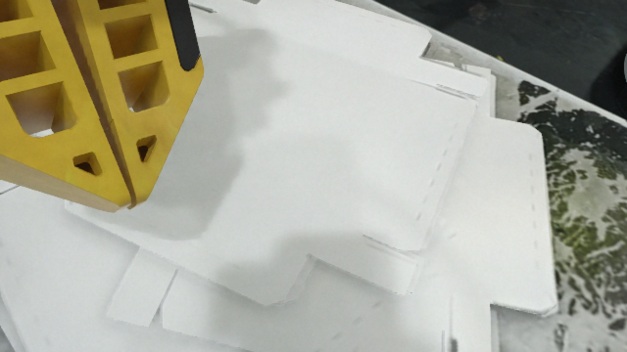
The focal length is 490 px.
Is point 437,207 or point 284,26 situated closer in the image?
point 437,207

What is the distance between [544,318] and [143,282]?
15.3 cm

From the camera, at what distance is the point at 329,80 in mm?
249

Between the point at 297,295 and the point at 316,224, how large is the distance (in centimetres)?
3.1

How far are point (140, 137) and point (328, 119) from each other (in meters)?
0.126

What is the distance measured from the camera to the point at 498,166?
222mm

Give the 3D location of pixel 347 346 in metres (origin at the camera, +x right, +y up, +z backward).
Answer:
(0.012, -0.059, -0.169)

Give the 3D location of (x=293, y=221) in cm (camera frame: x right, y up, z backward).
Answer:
(-0.8, -1.8, -19.6)

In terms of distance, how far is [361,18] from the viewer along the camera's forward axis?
28.3 cm

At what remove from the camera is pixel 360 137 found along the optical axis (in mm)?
226

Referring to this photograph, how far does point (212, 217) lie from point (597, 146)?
19.2cm

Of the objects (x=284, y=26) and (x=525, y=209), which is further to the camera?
(x=284, y=26)

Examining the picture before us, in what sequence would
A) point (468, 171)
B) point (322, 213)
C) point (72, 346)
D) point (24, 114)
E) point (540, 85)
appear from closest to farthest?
point (24, 114), point (72, 346), point (322, 213), point (468, 171), point (540, 85)

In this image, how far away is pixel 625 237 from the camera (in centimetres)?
21.2

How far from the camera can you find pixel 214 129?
225mm

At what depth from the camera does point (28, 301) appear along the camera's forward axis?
17.6cm

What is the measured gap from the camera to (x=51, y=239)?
0.192m
